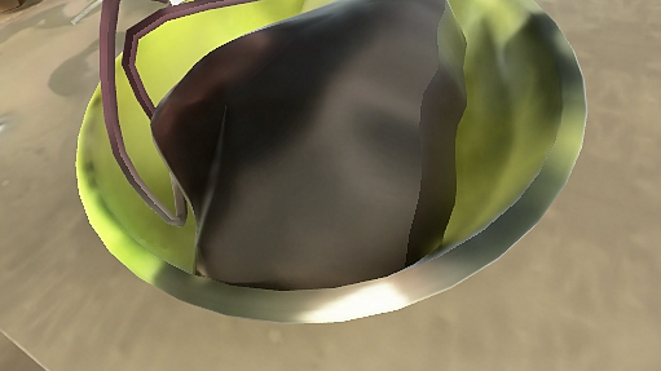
Operator: the depth at the dark curved scrap @ 265,180? Tell me briefly.
Robot: Roughly 8.8 cm.
Operator: Checking: how far is the spot at pixel 146,122 from my camera right now? Tell me briefly.
Robot: About 15.9 cm from the camera.
Operator: what's the real distance the spot at pixel 471,314 to the dark curved scrap @ 265,180
Tell me briefly.
Robot: Roughly 11.5 cm in a straight line.
Operator: depth from camera for the spot at pixel 192,323
Answer in a sentence.
Robot: The depth is 16.3 cm.
Operator: How much further from the lens than the spot at pixel 232,166 is the spot at pixel 462,212? Tell me briefly.
Robot: Just about 5.5 cm.
